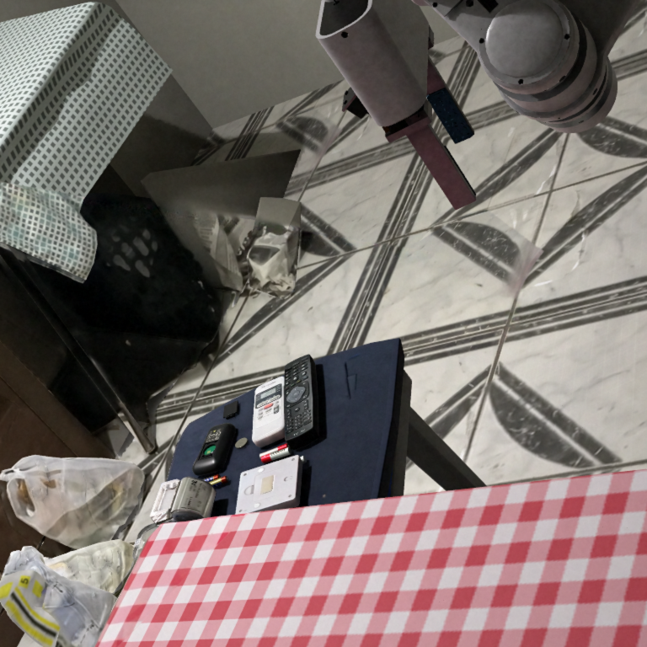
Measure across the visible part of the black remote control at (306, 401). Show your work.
True span ≈ 4.9 cm
Endpoints: (284, 402), (318, 401)
Span in the image = √((318 − 284)² + (402 − 401)²) = 34 px
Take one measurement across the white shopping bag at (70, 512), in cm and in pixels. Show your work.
True span ≈ 19.6 cm
Endpoints: (69, 546), (73, 457)
Span in the image = √((73 − 69)² + (546 − 457)²) = 89 px
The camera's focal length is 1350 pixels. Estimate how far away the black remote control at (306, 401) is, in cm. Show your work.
Distance from the camera = focal length × true span / span in the image = 1350 × 4.9 / 34 = 194.6 cm
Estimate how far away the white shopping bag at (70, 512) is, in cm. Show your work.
Distance from the camera = focal length × true span / span in the image = 1350 × 19.6 / 89 = 297.3 cm
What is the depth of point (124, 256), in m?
3.301
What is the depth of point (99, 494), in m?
3.023
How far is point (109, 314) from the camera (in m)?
3.228
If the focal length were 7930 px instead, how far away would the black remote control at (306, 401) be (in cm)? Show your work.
Distance from the camera = focal length × true span / span in the image = 7930 × 4.9 / 34 = 1142.9 cm
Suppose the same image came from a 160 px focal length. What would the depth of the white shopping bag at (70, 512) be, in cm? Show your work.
Distance from the camera = focal length × true span / span in the image = 160 × 19.6 / 89 = 35.2 cm
